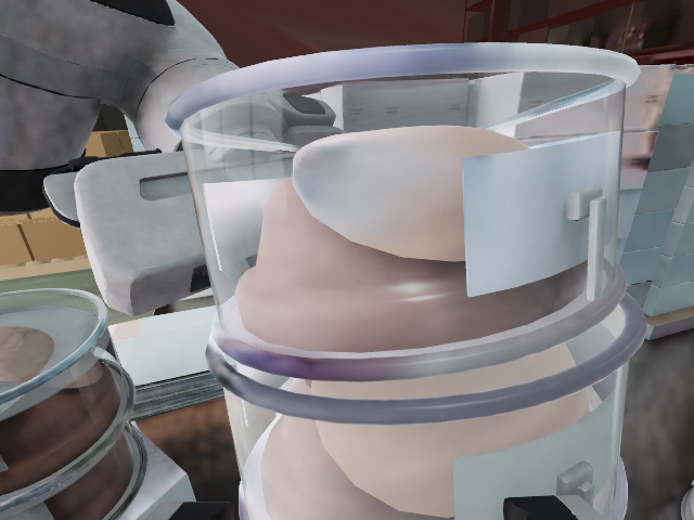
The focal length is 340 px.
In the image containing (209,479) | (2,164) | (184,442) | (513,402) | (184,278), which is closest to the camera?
(513,402)

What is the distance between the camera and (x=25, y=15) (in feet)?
0.507

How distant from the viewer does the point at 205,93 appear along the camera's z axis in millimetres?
63

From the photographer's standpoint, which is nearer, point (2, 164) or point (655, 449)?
point (2, 164)

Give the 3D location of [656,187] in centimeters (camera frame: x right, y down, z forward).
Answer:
(48.3, -11.3, 53.7)

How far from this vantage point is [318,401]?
67 millimetres

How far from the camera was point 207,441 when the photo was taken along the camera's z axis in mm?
496

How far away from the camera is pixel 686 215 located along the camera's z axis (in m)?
0.607

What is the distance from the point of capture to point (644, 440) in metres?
0.473

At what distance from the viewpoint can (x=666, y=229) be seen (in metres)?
0.580

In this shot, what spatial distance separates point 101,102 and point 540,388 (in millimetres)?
263

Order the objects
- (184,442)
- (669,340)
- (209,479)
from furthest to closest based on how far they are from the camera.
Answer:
(669,340), (184,442), (209,479)

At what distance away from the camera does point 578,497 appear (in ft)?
0.227

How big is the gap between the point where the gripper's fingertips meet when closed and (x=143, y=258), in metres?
0.131

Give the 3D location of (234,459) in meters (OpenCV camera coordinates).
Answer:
(-0.153, 0.272, 0.468)

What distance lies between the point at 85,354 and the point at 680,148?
2.493 feet

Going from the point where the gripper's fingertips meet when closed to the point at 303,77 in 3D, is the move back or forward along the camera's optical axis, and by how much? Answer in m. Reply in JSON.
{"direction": "back", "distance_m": 0.018}

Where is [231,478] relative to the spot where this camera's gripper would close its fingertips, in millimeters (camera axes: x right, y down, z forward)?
(-154, 223, 369)

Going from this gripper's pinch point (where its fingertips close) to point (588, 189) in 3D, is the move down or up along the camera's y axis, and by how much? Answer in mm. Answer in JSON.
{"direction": "up", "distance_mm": 74}

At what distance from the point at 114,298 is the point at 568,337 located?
0.168 meters

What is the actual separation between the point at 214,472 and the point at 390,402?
1.630 feet

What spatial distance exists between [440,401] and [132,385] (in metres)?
0.245

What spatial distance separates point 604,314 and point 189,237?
15.9 cm

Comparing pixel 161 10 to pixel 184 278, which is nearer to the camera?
pixel 184 278

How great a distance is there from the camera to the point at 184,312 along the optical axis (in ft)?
2.292

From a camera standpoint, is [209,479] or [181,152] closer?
[181,152]

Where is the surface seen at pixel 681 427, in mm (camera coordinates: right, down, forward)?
(477, 239, 490)
